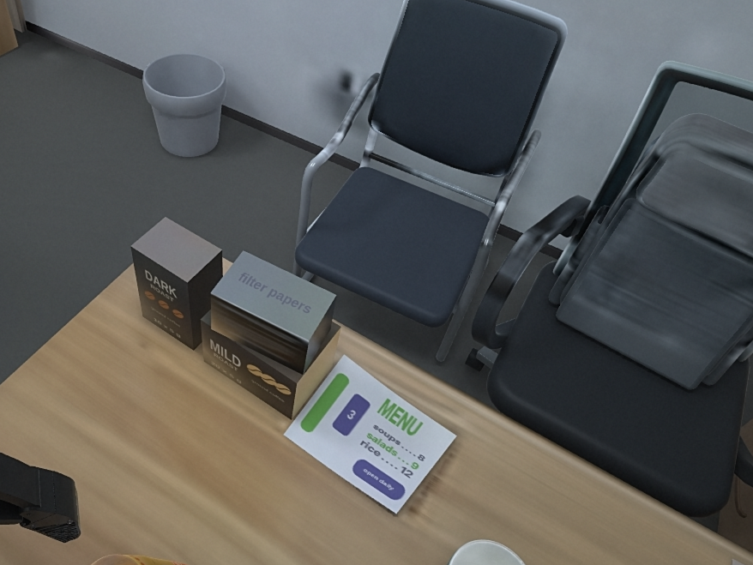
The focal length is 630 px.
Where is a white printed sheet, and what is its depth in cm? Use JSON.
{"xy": [360, 416], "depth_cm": 83.8}
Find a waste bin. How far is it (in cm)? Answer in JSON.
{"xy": [183, 105], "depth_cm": 206.3}
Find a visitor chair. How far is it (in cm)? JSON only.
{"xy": [436, 61], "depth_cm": 159.0}
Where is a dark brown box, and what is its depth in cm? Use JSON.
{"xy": [176, 265], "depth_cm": 79.1}
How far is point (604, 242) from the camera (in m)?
1.274
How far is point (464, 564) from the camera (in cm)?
69.7
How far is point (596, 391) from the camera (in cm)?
128.8
